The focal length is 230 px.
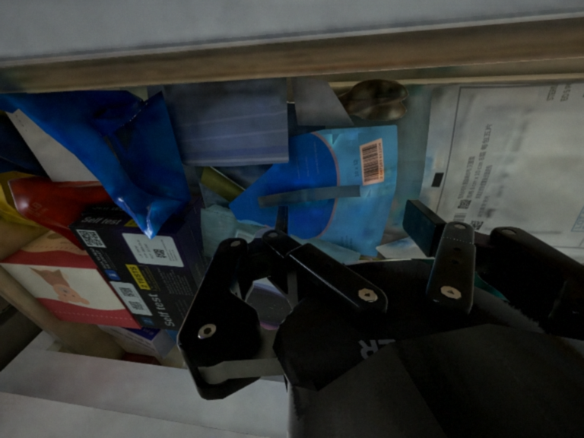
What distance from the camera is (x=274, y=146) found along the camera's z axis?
159 millimetres

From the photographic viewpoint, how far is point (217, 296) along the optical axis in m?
0.081

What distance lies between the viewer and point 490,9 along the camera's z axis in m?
0.070

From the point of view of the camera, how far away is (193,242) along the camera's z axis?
0.770ft

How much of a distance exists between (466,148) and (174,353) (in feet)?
1.694

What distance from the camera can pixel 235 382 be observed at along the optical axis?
0.075 meters

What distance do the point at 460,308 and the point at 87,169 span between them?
286 millimetres

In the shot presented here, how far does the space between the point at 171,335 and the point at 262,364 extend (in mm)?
360

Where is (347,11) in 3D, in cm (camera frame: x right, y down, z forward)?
(1.8, -6.7, 7.5)

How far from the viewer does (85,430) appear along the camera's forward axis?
0.239 meters

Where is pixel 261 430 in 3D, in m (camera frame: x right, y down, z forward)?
(-0.034, 0.235, 0.259)

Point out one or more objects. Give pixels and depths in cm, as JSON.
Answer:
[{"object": "light blue packet", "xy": [332, 192], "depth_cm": 17.1}, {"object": "crumpled blue sheet", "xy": [153, 185], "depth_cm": 21.7}]

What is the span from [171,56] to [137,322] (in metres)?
0.338

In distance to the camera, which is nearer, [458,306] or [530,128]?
[458,306]

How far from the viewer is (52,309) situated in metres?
0.329

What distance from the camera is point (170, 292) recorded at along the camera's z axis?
25.9 centimetres

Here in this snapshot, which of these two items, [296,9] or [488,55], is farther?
[488,55]

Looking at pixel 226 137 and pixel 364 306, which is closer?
pixel 364 306
